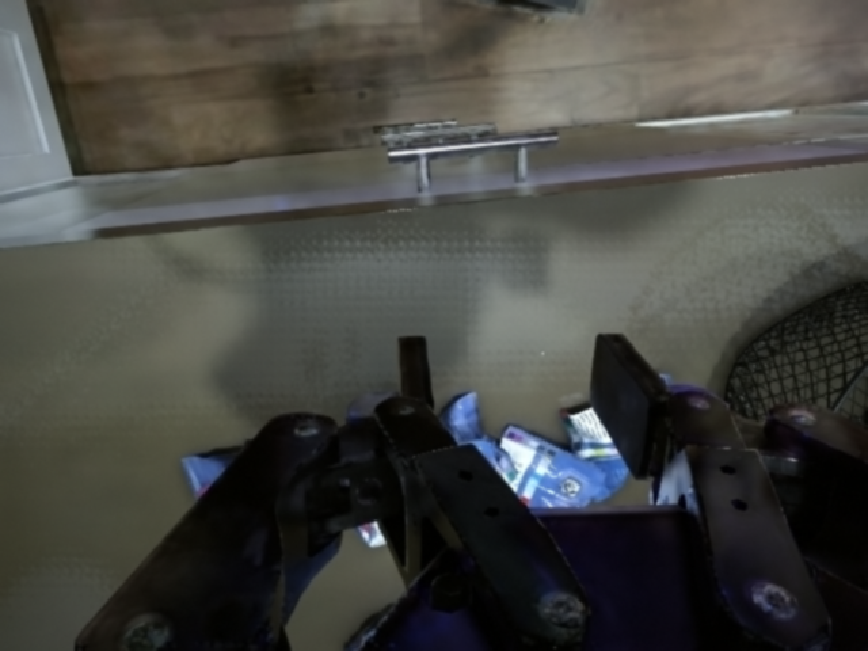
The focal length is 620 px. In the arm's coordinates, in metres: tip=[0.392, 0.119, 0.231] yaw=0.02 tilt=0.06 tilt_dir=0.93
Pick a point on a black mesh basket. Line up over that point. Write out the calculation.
Black mesh basket: at (848, 389)
Spot straight below the gripper: (436, 233)
Error right in the image ≈ 0.184 m
Error up in the image ≈ -0.055 m
Image right, in the arm's axes = (cos(yaw), sin(yaw)) = (cos(0.02), sin(0.02)) = (1.000, 0.020)
Image up, in the arm's axes = (-sin(yaw), cos(yaw)) = (-0.020, 1.000)
Move = error right × image right + error up × image up = 0.184 × (1.000, 0.020) + (-0.055) × (-0.020, 1.000) = (0.185, -0.051) m
Target = tip + move = (0.392, 0.119) + (0.185, -0.051) = (0.577, 0.068) m
Length of the move = √(0.185² + (-0.051)²) = 0.192 m
Already lined up (within 0.02 m)? 0.192 ≥ 0.02, so no
